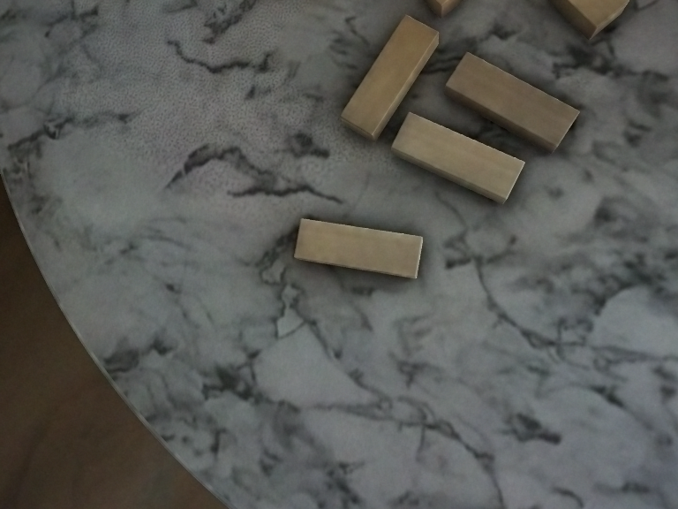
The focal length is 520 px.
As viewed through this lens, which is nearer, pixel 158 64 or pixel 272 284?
pixel 272 284

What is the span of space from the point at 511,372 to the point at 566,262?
0.240 feet

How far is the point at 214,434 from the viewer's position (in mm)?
337

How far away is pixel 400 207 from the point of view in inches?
13.07

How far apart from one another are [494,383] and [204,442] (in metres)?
0.187

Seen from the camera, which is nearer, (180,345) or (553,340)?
(553,340)

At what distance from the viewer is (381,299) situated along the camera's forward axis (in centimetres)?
32.8

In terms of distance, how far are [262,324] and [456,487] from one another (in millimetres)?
153

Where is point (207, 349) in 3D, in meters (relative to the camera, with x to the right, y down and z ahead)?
(-0.086, 0.062, 0.344)

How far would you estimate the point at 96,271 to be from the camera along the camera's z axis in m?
0.363

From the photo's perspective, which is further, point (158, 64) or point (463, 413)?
point (158, 64)

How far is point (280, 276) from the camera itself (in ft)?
1.117

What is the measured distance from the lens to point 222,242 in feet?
1.146

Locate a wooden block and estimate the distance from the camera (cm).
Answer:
(539, 115), 30.7 cm

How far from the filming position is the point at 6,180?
0.382m

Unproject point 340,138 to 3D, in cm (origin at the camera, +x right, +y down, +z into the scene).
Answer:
(0.1, -7.6, 34.3)

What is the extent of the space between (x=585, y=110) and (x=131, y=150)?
29.9cm

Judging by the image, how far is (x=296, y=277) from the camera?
33.9 centimetres
